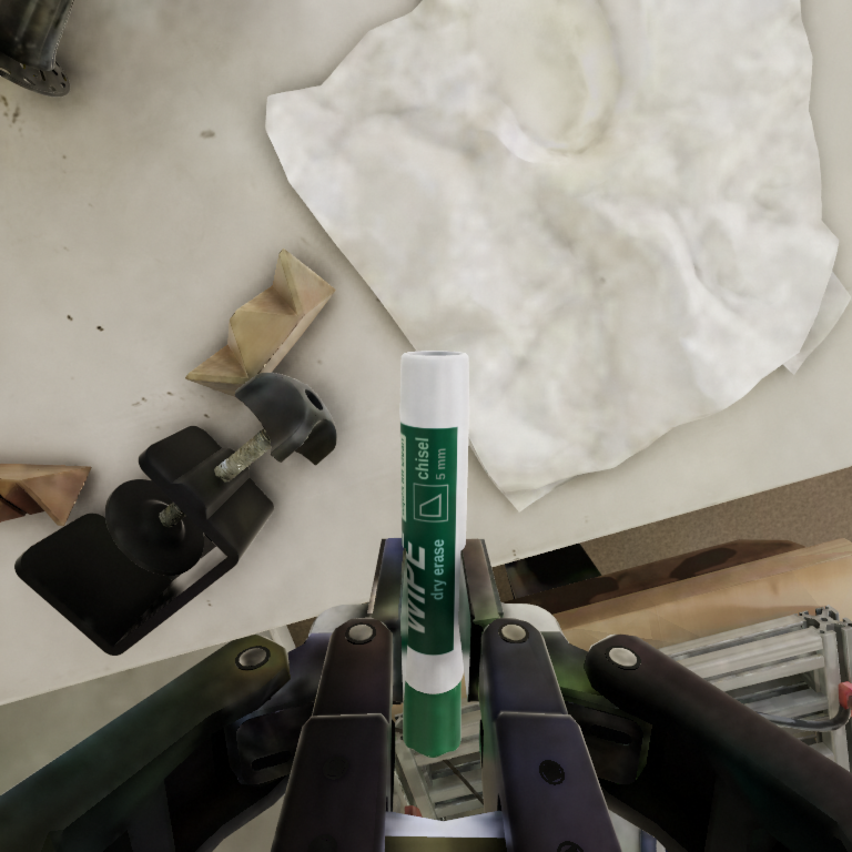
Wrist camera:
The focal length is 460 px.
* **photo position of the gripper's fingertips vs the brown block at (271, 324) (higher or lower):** Lower
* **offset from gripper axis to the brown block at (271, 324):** Left: 6 cm and up: 7 cm
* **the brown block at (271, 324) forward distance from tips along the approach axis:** 6 cm
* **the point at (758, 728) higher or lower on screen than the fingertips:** Lower
